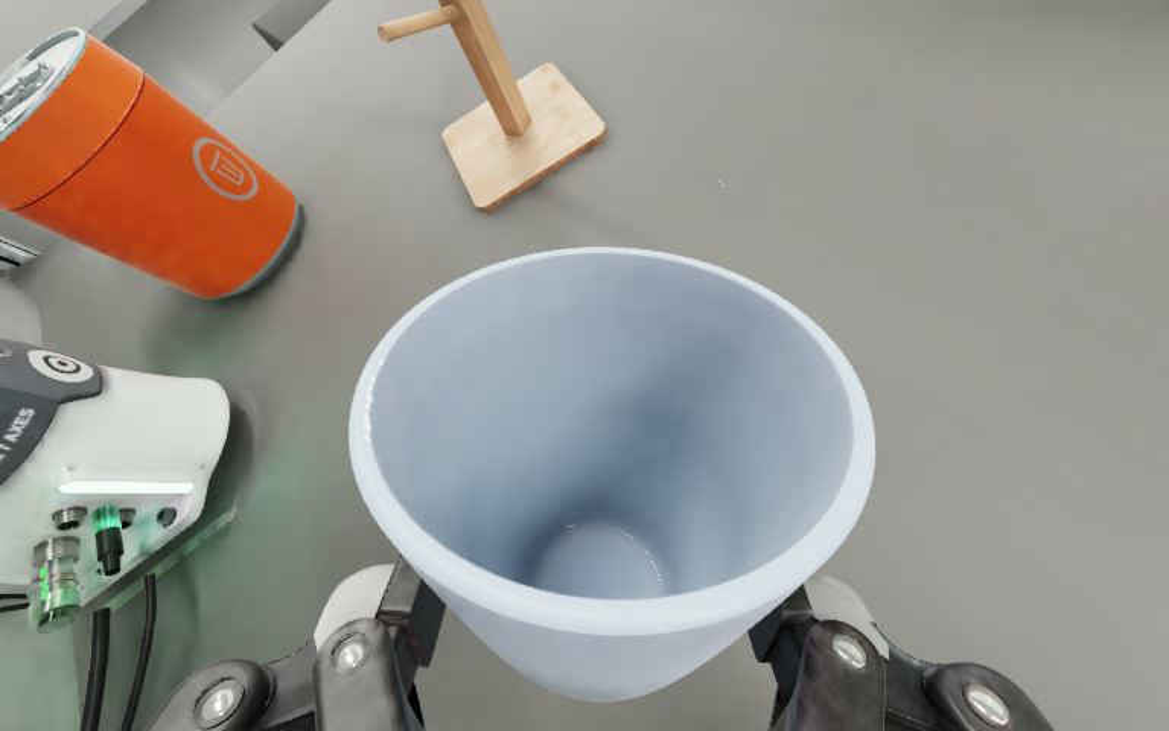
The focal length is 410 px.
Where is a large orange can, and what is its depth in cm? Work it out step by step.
Position in the image: (180, 201)
Edge pixels: (88, 248), (183, 103)
Size in pixels = √((183 − 88)² + (248 − 103)²) = 173 px
True size ≈ 17.2 cm
Distance from the camera = focal length × true size / size in pixels = 410 × 17.2 / 173 = 40.8 cm
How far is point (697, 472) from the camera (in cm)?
11.6
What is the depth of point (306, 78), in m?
0.684
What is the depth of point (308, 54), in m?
0.718
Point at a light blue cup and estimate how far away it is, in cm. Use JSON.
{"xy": [577, 448], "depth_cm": 13.3}
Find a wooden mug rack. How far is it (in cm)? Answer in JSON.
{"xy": [531, 111], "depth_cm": 45.7}
